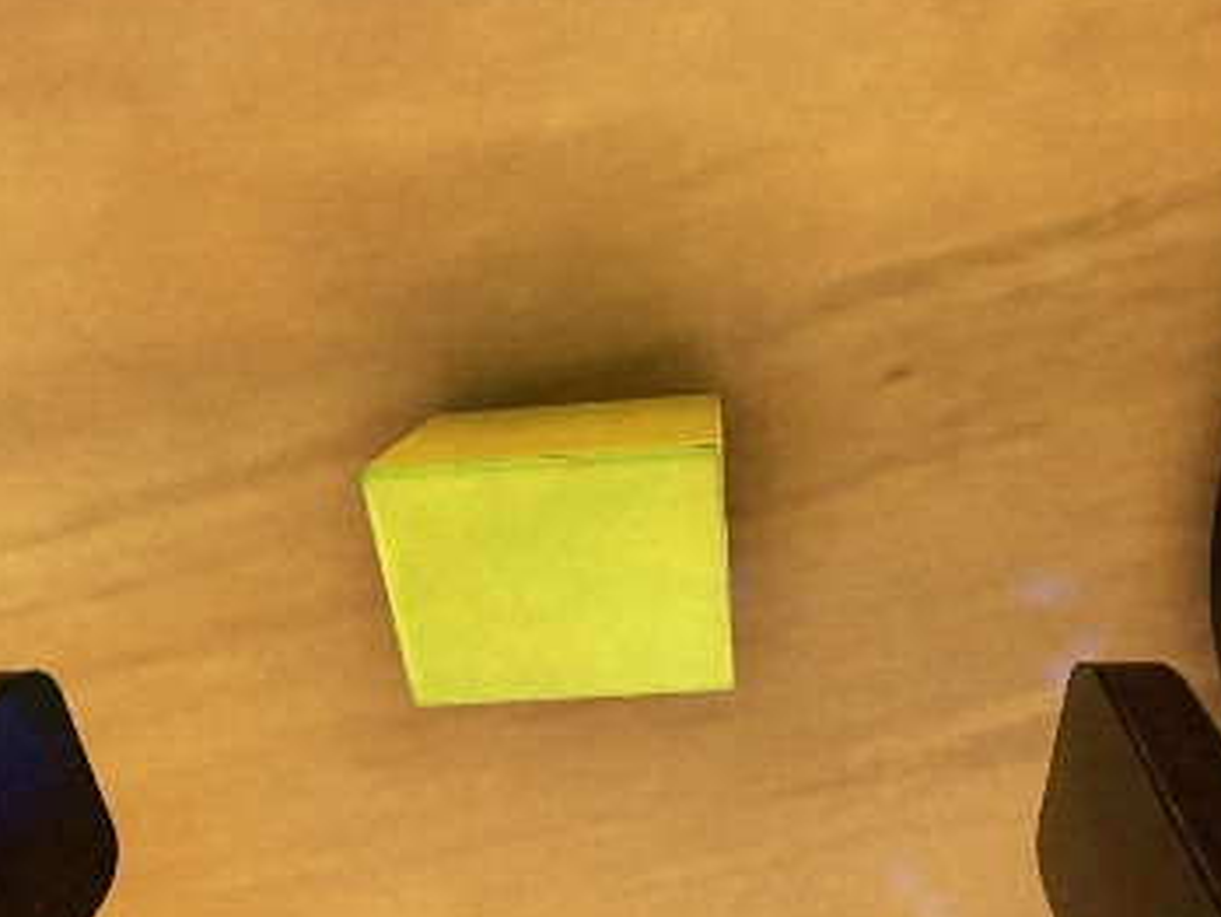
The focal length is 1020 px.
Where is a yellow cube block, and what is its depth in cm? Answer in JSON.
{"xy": [509, 519], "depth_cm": 9.7}
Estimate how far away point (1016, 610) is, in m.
0.14
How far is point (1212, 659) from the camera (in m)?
0.14
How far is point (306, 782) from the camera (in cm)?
14.9
